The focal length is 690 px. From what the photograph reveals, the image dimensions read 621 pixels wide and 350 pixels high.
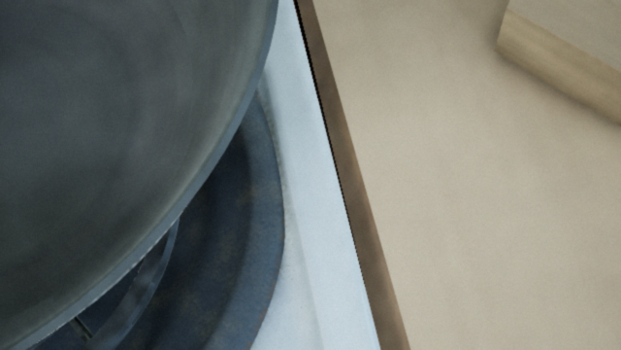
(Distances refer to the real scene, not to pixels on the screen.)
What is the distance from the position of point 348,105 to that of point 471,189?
2.53 inches

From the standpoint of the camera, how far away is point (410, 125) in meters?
0.297

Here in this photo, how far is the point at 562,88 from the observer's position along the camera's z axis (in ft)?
0.978

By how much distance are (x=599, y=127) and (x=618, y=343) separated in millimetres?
90

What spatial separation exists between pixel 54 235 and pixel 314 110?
4.54 inches

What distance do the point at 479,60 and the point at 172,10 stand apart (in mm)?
136

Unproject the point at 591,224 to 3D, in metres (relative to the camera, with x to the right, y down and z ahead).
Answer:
(0.110, 0.019, 0.272)

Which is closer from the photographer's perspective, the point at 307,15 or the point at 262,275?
the point at 262,275

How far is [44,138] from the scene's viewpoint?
0.920ft

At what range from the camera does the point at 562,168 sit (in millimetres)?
283

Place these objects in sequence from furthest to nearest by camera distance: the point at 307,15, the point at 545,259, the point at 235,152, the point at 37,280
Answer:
the point at 307,15 → the point at 235,152 → the point at 545,259 → the point at 37,280

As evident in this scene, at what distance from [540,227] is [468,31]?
99 mm

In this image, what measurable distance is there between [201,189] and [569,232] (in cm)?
15.1

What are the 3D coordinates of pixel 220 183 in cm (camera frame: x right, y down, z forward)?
(-3.8, 0.3, 29.1)

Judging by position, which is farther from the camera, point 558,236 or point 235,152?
point 235,152

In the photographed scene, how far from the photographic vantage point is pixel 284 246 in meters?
0.273

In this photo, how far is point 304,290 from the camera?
0.262 m

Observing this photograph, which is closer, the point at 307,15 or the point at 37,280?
the point at 37,280

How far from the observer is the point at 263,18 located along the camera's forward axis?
20.3cm

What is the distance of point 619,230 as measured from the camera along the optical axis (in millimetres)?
270

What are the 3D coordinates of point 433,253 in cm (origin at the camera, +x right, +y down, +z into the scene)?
(4.8, 3.1, 27.0)

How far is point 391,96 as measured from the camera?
0.997 feet

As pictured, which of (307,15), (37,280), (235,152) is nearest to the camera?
(37,280)
